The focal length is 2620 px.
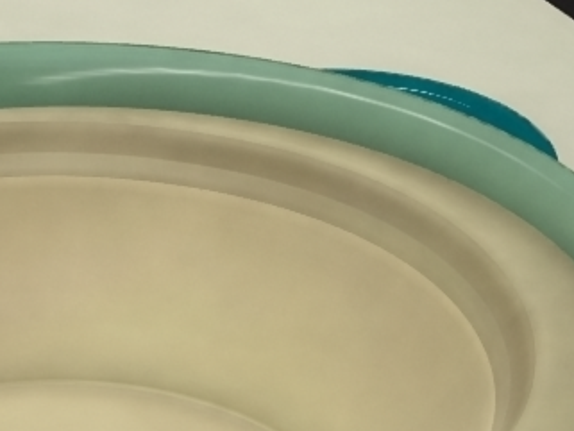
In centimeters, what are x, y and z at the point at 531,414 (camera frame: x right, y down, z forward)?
(3.2, 2.6, 33.9)

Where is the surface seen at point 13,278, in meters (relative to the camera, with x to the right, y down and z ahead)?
(-0.043, 0.010, 0.416)

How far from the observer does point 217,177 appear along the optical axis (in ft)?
1.352

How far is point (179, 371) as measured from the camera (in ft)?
1.352

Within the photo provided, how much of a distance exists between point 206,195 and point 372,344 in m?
0.038

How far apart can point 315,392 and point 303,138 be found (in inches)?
1.60

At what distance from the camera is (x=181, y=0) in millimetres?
677

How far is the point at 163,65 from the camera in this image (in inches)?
16.51

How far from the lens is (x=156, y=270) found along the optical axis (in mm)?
416

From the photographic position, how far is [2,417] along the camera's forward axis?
40.3cm

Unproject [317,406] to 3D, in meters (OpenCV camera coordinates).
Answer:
(0.005, 0.029, 0.400)

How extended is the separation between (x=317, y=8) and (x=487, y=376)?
12.60 inches

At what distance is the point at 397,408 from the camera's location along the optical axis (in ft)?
1.271

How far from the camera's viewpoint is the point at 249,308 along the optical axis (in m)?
0.410

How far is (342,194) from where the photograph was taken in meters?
0.403
